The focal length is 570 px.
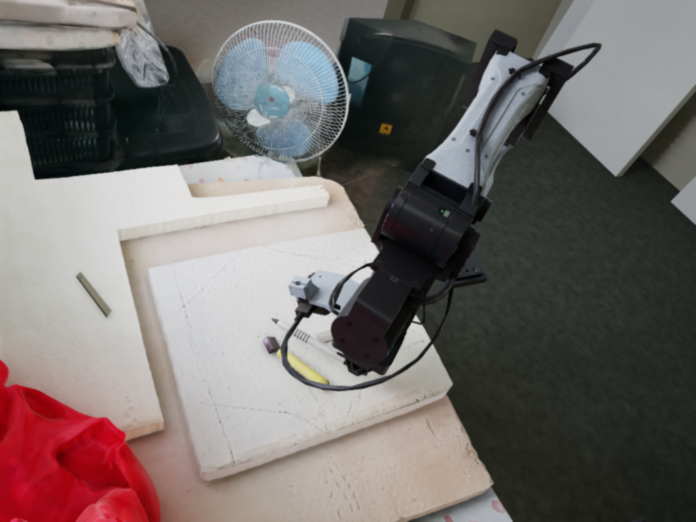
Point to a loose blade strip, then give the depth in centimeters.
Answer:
(98,300), 72.2 centimeters

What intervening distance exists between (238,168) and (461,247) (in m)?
0.614

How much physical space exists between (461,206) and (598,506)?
1.320m

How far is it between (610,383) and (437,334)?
4.756 feet

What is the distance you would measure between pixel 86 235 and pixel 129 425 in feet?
0.954

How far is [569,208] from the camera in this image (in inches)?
90.75

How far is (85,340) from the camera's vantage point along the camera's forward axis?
68.5 cm

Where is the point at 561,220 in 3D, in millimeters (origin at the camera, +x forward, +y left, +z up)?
(2240, -840, 159)

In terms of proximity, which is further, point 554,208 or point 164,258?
point 554,208

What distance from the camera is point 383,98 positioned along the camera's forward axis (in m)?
2.016

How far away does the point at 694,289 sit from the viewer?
2.161 m

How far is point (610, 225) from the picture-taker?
2298mm

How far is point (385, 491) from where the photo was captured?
0.678 m

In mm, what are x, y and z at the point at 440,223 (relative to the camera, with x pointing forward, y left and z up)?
(491, -79, 32)

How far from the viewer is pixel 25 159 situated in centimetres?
84.7

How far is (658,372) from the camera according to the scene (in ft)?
6.036

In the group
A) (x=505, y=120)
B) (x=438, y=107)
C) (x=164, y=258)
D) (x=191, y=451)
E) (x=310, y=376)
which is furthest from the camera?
(x=438, y=107)

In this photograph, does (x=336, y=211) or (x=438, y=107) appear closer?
(x=336, y=211)
